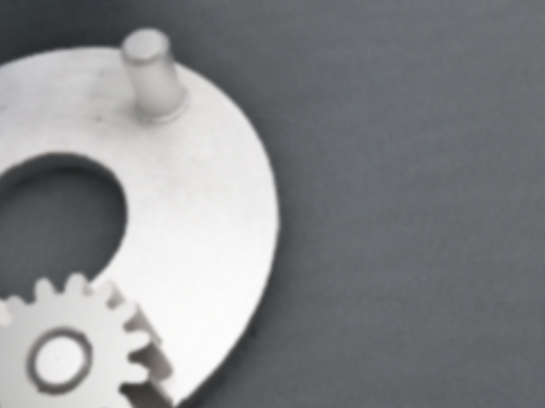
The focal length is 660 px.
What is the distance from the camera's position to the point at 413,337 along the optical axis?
0.17 m

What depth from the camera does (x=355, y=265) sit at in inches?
7.25

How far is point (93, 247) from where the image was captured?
192 mm

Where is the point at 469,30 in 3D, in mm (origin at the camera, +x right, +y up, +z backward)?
(62, 55, -224)

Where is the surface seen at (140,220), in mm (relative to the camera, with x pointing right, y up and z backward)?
(-39, -5, -186)

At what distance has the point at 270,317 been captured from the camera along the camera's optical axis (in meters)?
0.18

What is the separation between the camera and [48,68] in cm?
21.9

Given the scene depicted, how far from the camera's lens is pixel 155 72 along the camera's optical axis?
18.7 cm

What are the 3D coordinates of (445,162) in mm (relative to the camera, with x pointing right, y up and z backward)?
(49, 11, -199)

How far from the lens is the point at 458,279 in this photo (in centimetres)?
18.0

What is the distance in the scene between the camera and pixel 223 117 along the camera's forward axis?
7.99 inches

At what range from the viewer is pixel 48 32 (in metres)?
0.24
